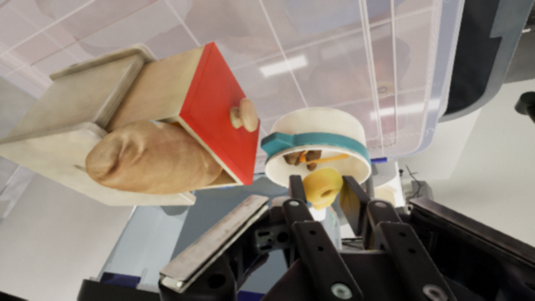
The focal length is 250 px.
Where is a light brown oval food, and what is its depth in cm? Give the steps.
Pixel: (180, 157)
Endpoints: (150, 193), (159, 121)
Size in pixels = √((159 − 150)² + (193 − 121)²) = 73 px
True size ≈ 5.4 cm
Depth = focal length × true size ÷ size in pixels = 250 × 5.4 ÷ 73 = 18.5 cm
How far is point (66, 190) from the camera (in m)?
0.994
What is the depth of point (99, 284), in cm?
50.0
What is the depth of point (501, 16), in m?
0.259
